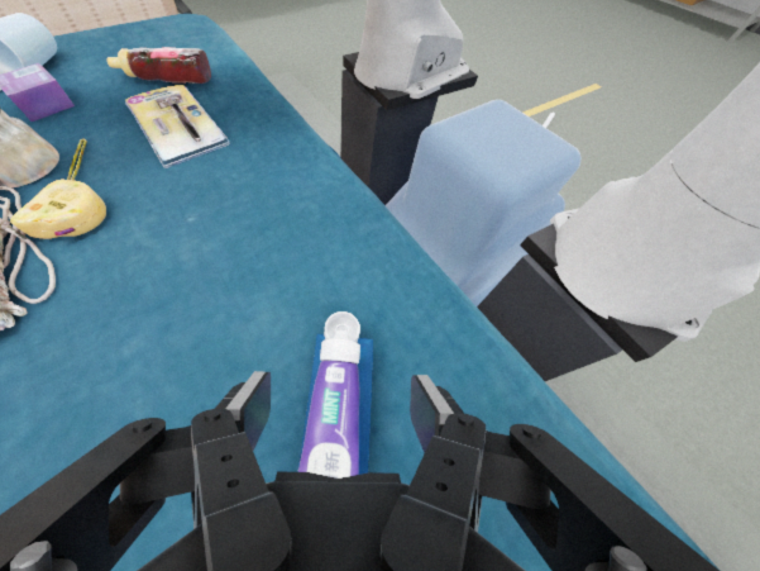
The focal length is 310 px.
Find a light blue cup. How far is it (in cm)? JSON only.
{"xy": [24, 44], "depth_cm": 51.4}
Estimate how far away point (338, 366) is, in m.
0.240
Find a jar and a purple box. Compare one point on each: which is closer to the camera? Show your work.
Jar: pixel (4, 163), depth ≈ 38.6 cm
Purple box: pixel (36, 98), depth ≈ 47.3 cm
Comparison: 38.6 < 47.3
Closer: jar
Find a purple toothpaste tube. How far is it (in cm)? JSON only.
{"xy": [337, 436], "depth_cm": 22.6}
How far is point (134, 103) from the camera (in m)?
0.510
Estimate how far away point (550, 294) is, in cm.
37.7
